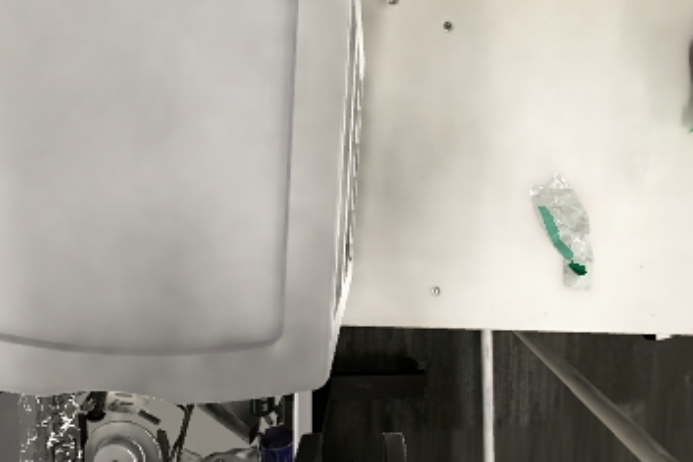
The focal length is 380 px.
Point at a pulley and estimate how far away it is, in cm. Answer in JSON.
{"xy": [122, 451], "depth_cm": 20.9}
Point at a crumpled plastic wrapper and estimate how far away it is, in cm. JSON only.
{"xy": [558, 207], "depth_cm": 31.6}
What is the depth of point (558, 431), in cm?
123.0
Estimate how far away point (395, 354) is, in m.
1.208
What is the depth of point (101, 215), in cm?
15.4
